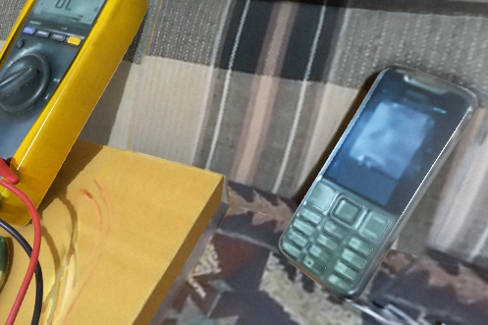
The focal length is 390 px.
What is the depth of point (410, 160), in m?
0.191
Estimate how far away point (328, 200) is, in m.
0.204
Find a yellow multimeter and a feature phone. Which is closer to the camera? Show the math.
Yellow multimeter: pixel (47, 115), depth ≈ 23.8 cm
Feature phone: pixel (392, 158), depth ≈ 19.5 cm
Compare the depths: 19.5 < 23.8
Closer to the camera: feature phone
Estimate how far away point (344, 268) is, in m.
0.194
